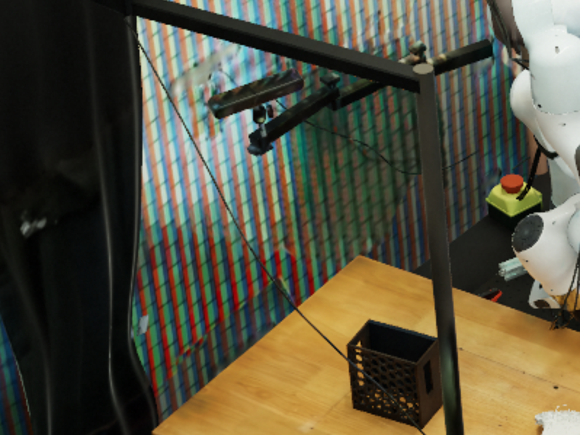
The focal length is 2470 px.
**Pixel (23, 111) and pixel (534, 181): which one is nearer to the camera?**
Pixel (23, 111)

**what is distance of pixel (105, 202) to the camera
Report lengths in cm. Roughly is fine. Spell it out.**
Four hundred nine centimetres

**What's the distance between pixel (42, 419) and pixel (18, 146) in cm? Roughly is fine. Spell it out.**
Forty-nine centimetres

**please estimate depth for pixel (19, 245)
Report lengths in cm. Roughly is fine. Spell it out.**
Three hundred ninety-nine centimetres

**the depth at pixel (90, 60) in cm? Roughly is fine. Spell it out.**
Three hundred ninety-seven centimetres

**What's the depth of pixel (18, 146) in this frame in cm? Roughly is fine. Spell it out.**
Three hundred ninety-three centimetres

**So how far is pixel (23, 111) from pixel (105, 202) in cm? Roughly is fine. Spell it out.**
Twenty-six centimetres

